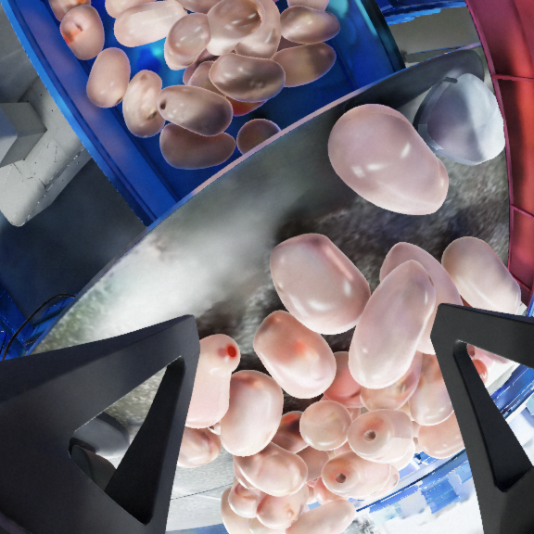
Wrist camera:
**Question:** Is the spot at pixel (474, 256) positioned less than 50 centimetres from the arm's fingertips? Return a boolean.
**Answer:** True

**Question:** which direction should the robot hand go, and how much, to face the spot at pixel (247, 353) straight on
Roughly is fine. Spell it out.
**Answer:** Six centimetres to the left / sixteen centimetres down.

**Question:** How far should the end effector advance along its axis to be level with the spot at pixel (453, 286)? Roughly is fine. Spell it out.
**Answer:** Thirteen centimetres.

**Question:** Lateral shift needed to align the end effector with the spot at pixel (453, 286)? Roughly is fine. Spell it out.
**Answer:** Fourteen centimetres to the right.

